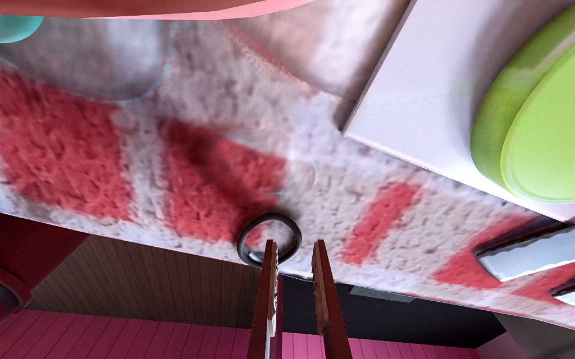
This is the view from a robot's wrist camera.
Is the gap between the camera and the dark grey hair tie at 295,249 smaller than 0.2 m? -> yes
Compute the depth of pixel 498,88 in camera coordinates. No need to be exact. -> Looks like 0.08 m.
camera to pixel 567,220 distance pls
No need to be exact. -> Around 0.12 m.
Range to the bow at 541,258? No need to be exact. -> Its depth is about 0.14 m.
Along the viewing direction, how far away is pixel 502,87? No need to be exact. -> I'd estimate 0.08 m.
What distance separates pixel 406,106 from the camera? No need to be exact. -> Estimated at 0.08 m.
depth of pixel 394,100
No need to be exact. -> That's 0.08 m.
